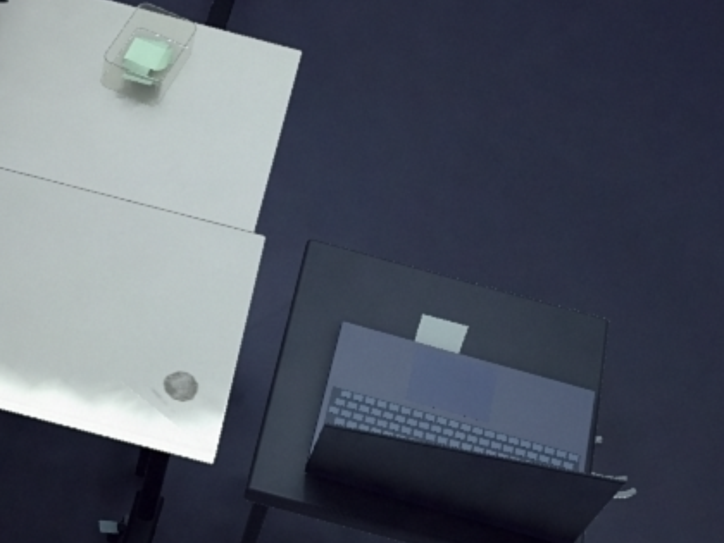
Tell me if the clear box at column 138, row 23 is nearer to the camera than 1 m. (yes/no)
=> No.
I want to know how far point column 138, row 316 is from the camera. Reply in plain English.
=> The depth of point column 138, row 316 is 2.91 m.
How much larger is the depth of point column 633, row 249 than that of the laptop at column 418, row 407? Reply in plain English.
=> Relative to the laptop at column 418, row 407, point column 633, row 249 is further back by 1.15 m.
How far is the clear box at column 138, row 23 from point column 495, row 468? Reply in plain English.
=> A string stretched from the clear box at column 138, row 23 to point column 495, row 468 would measure 0.96 m.
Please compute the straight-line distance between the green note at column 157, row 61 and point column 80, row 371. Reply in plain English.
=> The segment joining the green note at column 157, row 61 and point column 80, row 371 has a length of 0.61 m.
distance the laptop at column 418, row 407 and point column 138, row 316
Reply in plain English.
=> From the laptop at column 418, row 407 to point column 138, row 316 it is 0.47 m.
